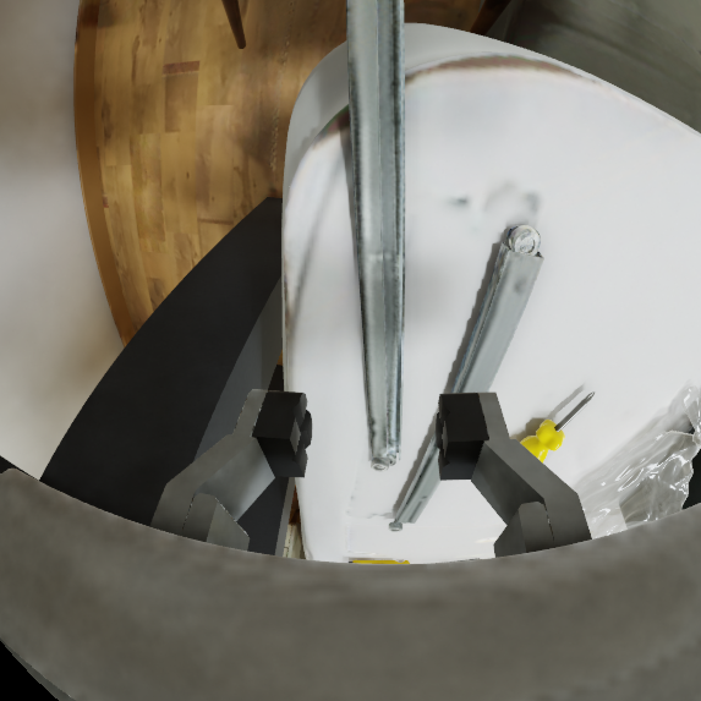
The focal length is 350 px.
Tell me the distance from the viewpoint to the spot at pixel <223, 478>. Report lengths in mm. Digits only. 72
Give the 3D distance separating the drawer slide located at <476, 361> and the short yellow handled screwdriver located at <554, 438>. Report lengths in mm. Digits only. 94
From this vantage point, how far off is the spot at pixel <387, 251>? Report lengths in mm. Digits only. 149
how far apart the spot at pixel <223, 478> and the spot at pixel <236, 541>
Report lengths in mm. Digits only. 15
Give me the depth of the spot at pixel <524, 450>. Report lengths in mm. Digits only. 68
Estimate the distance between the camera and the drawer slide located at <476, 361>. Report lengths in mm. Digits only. 174
